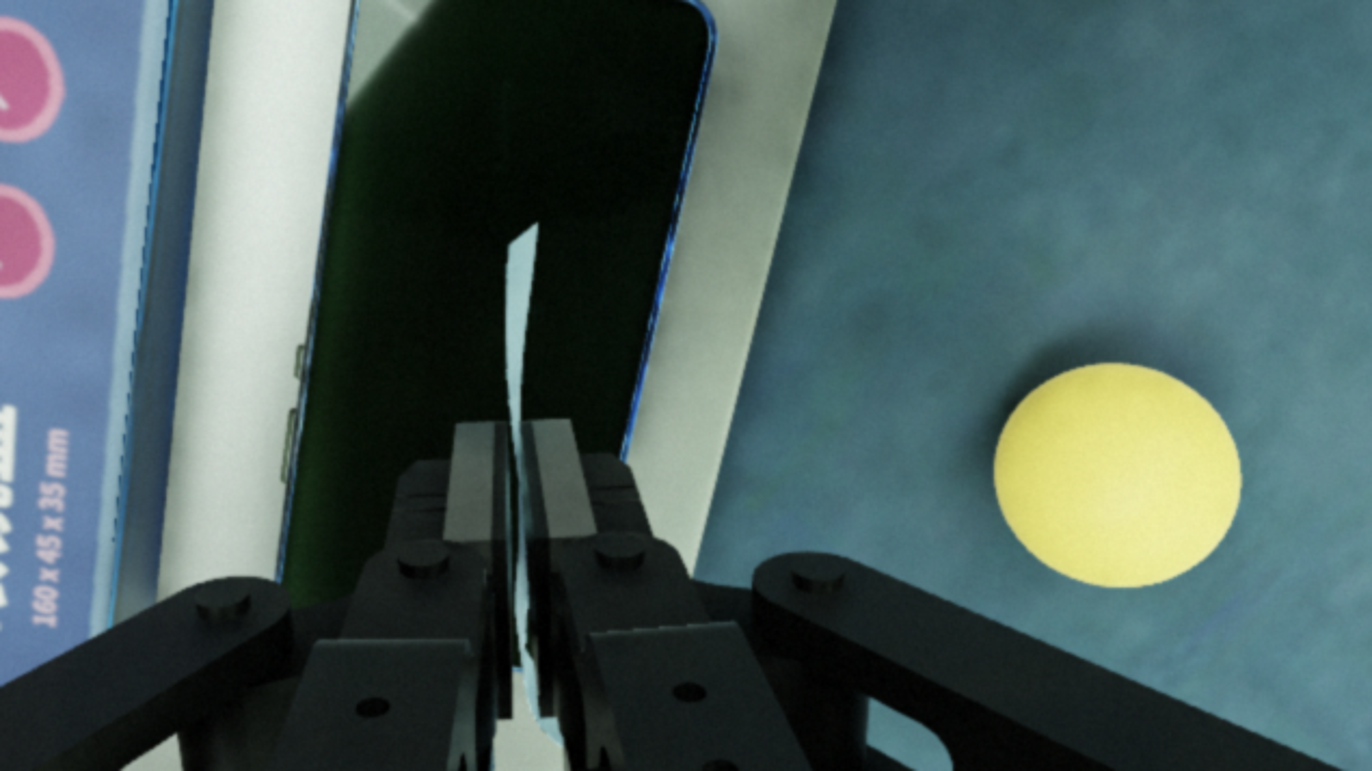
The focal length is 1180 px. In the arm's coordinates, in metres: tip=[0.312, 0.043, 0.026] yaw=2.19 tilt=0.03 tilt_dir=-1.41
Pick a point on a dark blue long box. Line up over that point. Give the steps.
Dark blue long box: pixel (72, 76)
Spot straight below the gripper: (519, 298)
Error right in the picture ≈ -0.079 m
Error up in the picture ≈ 0.051 m
Picture right, in the arm's axes = (cos(yaw), sin(yaw)) = (cos(2.19), sin(2.19)) = (-0.580, 0.814)
Picture up, in the arm's axes = (-sin(yaw), cos(yaw)) = (-0.814, -0.580)
Move = error right × picture right + error up × picture up = -0.079 × (-0.580, 0.814) + 0.051 × (-0.814, -0.580) = (0.004, -0.094) m
Target = tip + move = (0.312, 0.043) + (0.004, -0.094) = (0.316, -0.051) m
Length of the move = √(0.004² + (-0.094)²) = 0.094 m
Lined up before moving (within 0.02 m)? 0.094 ≥ 0.02, so no
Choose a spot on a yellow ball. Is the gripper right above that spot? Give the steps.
Yellow ball: pixel (1128, 452)
Spot straight below the gripper: (519, 298)
Error right in the picture ≈ 0.126 m
Error up in the picture ≈ -0.030 m
Picture right, in the arm's axes = (cos(yaw), sin(yaw)) = (cos(2.19), sin(2.19)) = (-0.580, 0.814)
Picture up, in the arm's axes = (-sin(yaw), cos(yaw)) = (-0.814, -0.580)
Move = error right × picture right + error up × picture up = 0.126 × (-0.580, 0.814) + (-0.030) × (-0.814, -0.580) = (-0.049, 0.120) m
Target = tip + move = (0.312, 0.043) + (-0.049, 0.120) = (0.263, 0.163) m
Length of the move = √((-0.049)² + 0.120²) = 0.130 m
Lined up (within 0.02 m)? 0.130 ≥ 0.02, so no
